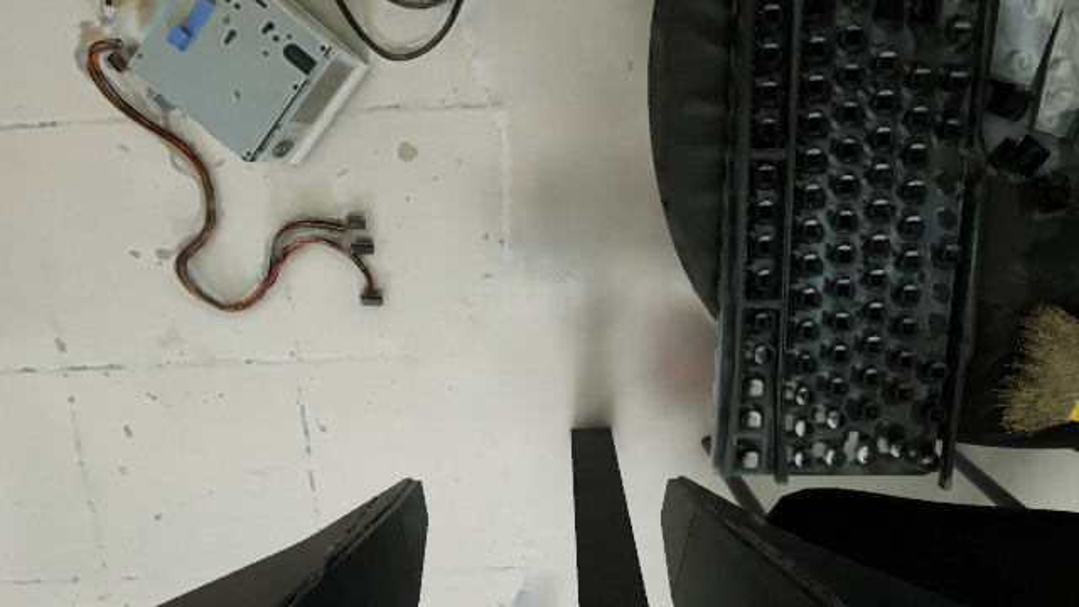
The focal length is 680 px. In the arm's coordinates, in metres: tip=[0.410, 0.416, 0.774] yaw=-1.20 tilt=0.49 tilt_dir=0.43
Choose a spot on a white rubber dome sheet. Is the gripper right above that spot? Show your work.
White rubber dome sheet: at (1025, 44)
Where the gripper would land: (557, 221)
Error right in the picture ≈ 0.247 m
Error up in the picture ≈ 0.117 m
Picture right, in the arm's axes = (cos(yaw), sin(yaw)) = (cos(-1.20), sin(-1.20)) = (0.362, -0.932)
Picture up, in the arm's axes = (-sin(yaw), cos(yaw)) = (0.932, 0.362)
Move = error right × picture right + error up × picture up = 0.247 × (0.362, -0.932) + 0.117 × (0.932, 0.362) = (0.198, -0.188) m
Goal = tip + move = (0.410, 0.416) + (0.198, -0.188) = (0.608, 0.228) m
Distance to move = √(0.198² + (-0.188)²) = 0.273 m
Lined up (within 0.02 m)? 0.273 ≥ 0.02, so no
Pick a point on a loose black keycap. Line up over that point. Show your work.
Loose black keycap: at (1014, 102)
Where the gripper would land: (557, 221)
Error right in the picture ≈ 0.245 m
Error up in the picture ≈ 0.089 m
Picture right, in the arm's axes = (cos(yaw), sin(yaw)) = (cos(-1.20), sin(-1.20)) = (0.362, -0.932)
Picture up, in the arm's axes = (-sin(yaw), cos(yaw)) = (0.932, 0.362)
Move = error right × picture right + error up × picture up = 0.245 × (0.362, -0.932) + 0.089 × (0.932, 0.362) = (0.172, -0.196) m
Goal = tip + move = (0.410, 0.416) + (0.172, -0.196) = (0.582, 0.220) m
Distance to move = √(0.172² + (-0.196)²) = 0.261 m
Lined up before the move (within 0.02 m)? 0.261 ≥ 0.02, so no
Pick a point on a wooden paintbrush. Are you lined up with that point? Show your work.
Wooden paintbrush: at (1046, 373)
Where the gripper would land: (557, 221)
Error right in the picture ≈ 0.276 m
Error up in the picture ≈ -0.059 m
Picture right, in the arm's axes = (cos(yaw), sin(yaw)) = (cos(-1.20), sin(-1.20)) = (0.362, -0.932)
Picture up, in the arm's axes = (-sin(yaw), cos(yaw)) = (0.932, 0.362)
Move = error right × picture right + error up × picture up = 0.276 × (0.362, -0.932) + (-0.059) × (0.932, 0.362) = (0.045, -0.279) m
Goal = tip + move = (0.410, 0.416) + (0.045, -0.279) = (0.455, 0.137) m
Distance to move = √(0.045² + (-0.279)²) = 0.283 m
Lined up (within 0.02 m)? 0.283 ≥ 0.02, so no
